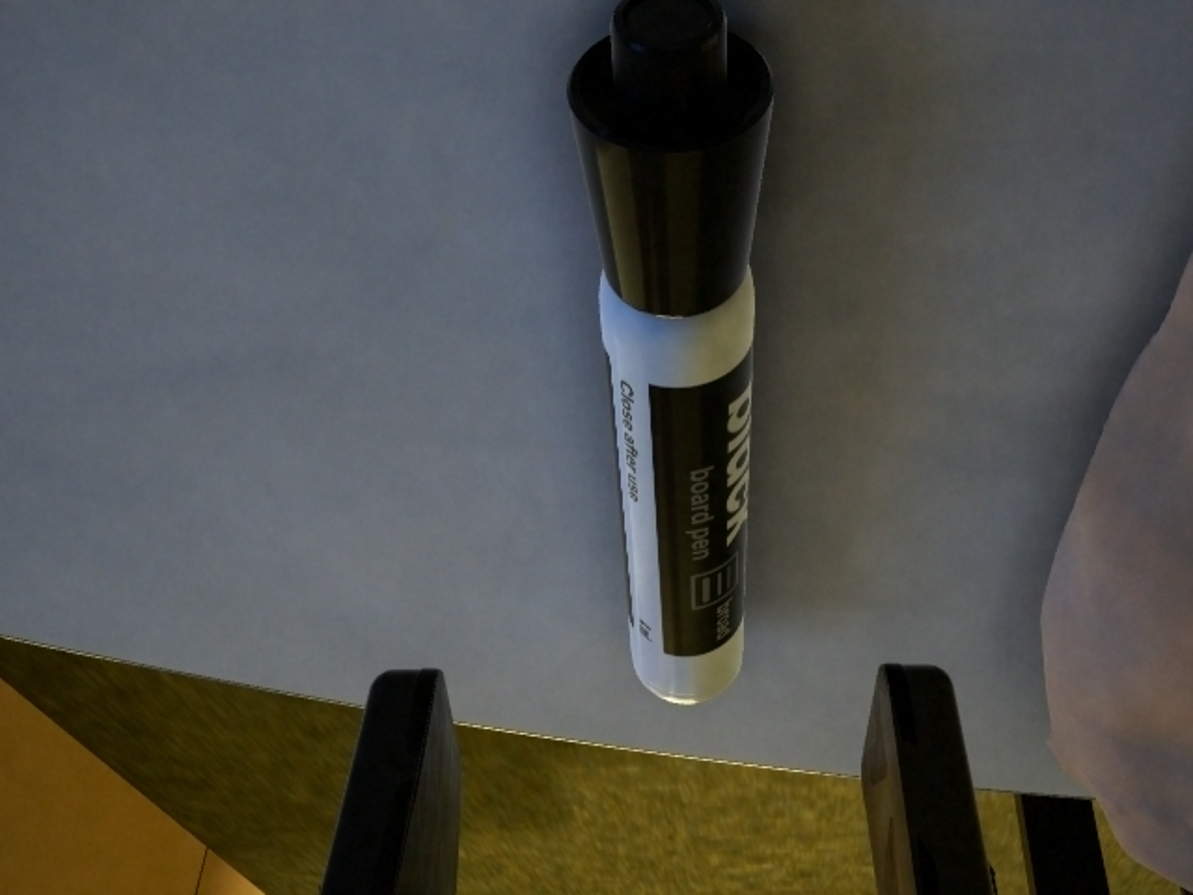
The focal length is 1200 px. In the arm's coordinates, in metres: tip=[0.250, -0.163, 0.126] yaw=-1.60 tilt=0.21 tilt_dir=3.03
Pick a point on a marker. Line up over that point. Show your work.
Marker: pixel (670, 424)
Where the gripper would land: (668, 450)
Gap right in the image: about 0.000 m
Gap up in the image: about 0.005 m
Image right, in the arm's axes = (cos(yaw), sin(yaw)) = (cos(-1.60), sin(-1.60)) = (-0.029, -1.000)
Image up, in the arm's axes = (-sin(yaw), cos(yaw)) = (1.000, -0.029)
Move = gap right * image right + gap up * image up = 0.000 * (-0.029, -1.000) + 0.005 * (1.000, -0.029) = (0.005, 0.000) m
Goal = tip + move = (0.250, -0.163) + (0.005, 0.000) = (0.255, -0.163) m
Distance to move = sqrt(0.005^2 + 0.000^2) = 0.005 m
Already lined up (within 0.02 m)? 0.005 < 0.02, so yes
